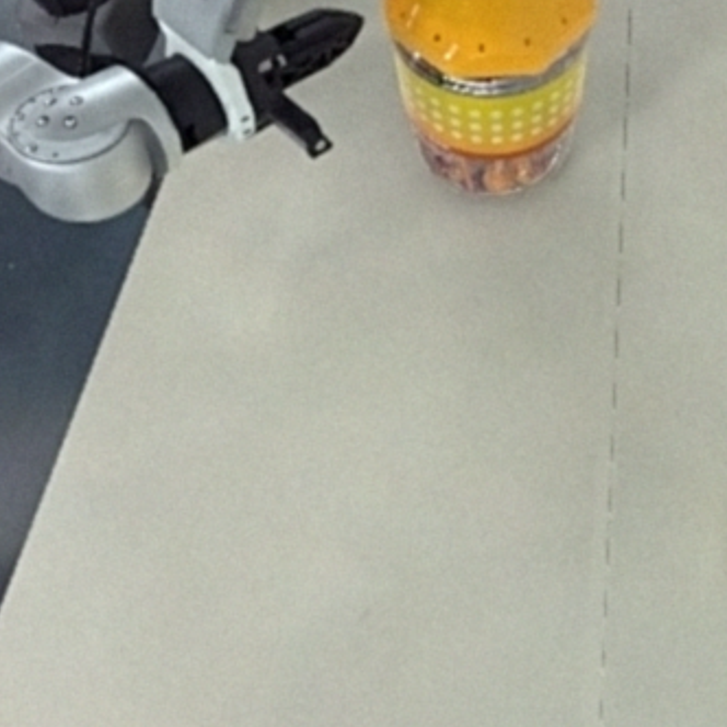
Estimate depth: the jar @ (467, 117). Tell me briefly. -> 20.4 in or so.
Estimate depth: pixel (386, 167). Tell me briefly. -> 26.4 in or so.
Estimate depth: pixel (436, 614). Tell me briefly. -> 21.8 in or so.
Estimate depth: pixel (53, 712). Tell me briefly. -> 22.9 in or so.
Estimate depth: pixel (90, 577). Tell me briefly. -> 23.8 in or so.
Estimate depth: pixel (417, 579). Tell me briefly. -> 22.1 in or so.
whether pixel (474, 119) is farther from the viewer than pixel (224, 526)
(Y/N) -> N
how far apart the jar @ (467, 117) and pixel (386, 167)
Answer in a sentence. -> I'd say 6.3 in.
